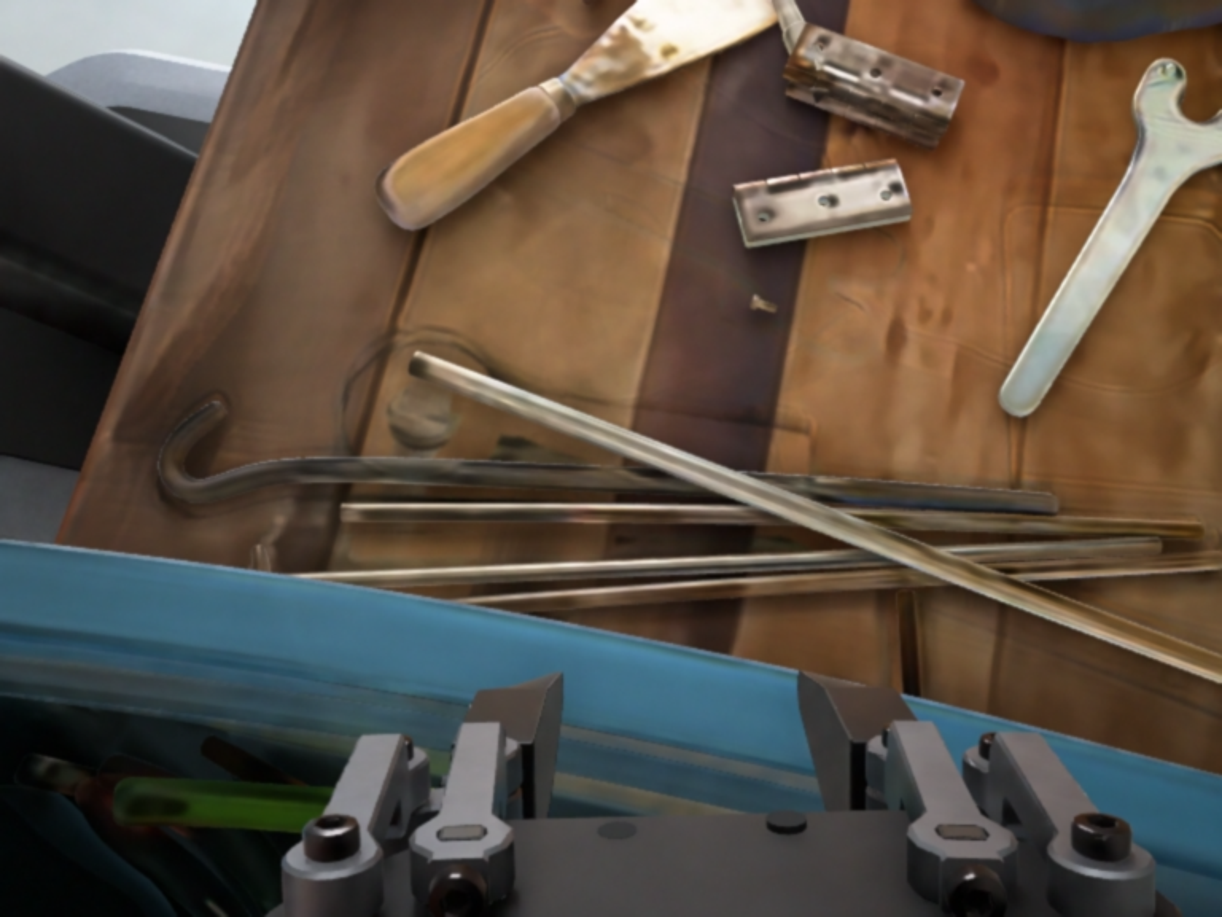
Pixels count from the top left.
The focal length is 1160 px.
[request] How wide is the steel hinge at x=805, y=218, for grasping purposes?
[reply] 24 mm.
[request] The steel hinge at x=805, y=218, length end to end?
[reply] 64 mm.
